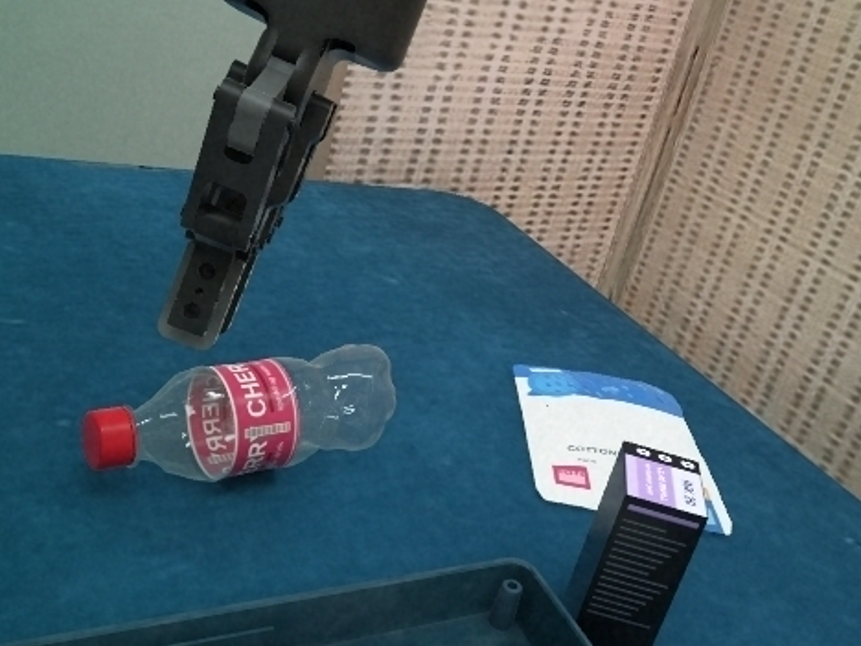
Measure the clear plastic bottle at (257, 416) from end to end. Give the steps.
Physical size ≈ 14.1 cm
Endpoints: (136, 434), (395, 396)
Apparent size = √((395 - 136)² + (434 - 396)²) = 262 px
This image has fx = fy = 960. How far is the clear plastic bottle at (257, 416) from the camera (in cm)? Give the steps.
Depth = focal length × physical size / apparent size = 960 × 14.1 / 262 = 51.7 cm
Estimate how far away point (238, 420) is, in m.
0.49
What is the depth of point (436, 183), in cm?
107.2
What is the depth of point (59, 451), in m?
0.50
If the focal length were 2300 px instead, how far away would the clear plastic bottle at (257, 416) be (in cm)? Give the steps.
Depth = focal length × physical size / apparent size = 2300 × 14.1 / 262 = 123.8 cm
